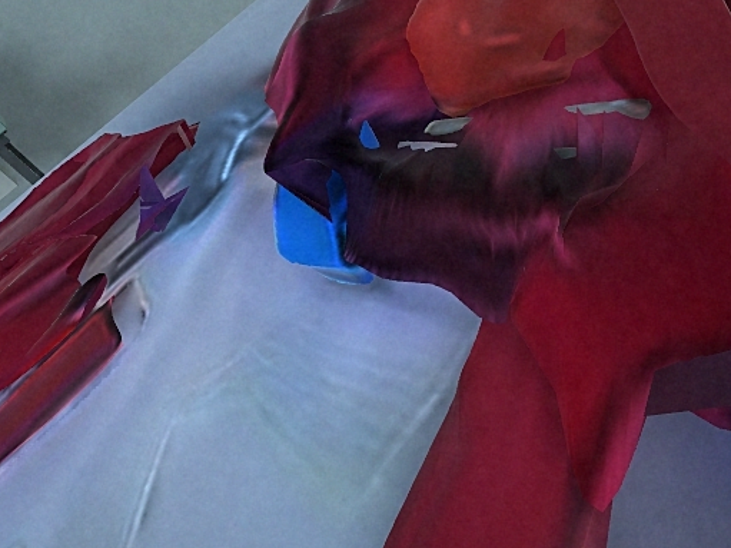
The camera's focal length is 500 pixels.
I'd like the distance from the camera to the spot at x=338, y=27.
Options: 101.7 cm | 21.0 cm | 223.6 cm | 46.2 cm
21.0 cm

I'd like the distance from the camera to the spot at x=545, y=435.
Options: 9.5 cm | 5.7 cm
9.5 cm

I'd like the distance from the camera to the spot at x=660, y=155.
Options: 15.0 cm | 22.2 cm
15.0 cm

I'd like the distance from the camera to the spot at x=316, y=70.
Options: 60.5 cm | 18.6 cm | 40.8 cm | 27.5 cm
18.6 cm

